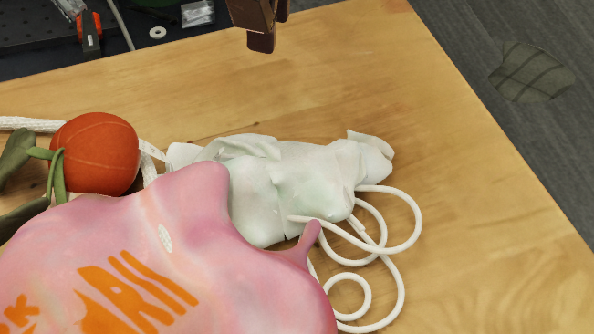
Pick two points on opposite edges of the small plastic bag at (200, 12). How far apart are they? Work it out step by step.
Real size ~ 4.3 cm
Opposite edges: (181, 16), (214, 10)
Size in the image = sqrt((214 - 181)**2 + (16 - 10)**2) = 34 px
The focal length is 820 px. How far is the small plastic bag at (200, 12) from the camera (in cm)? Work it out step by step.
Distance = focal length * real size / size in the image = 820 * 4.3 / 34 = 103.7 cm
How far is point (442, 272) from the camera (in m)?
0.706
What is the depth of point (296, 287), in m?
0.615
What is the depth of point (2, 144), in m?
0.766
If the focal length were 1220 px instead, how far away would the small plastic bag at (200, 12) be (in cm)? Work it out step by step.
Distance = focal length * real size / size in the image = 1220 * 4.3 / 34 = 154.3 cm
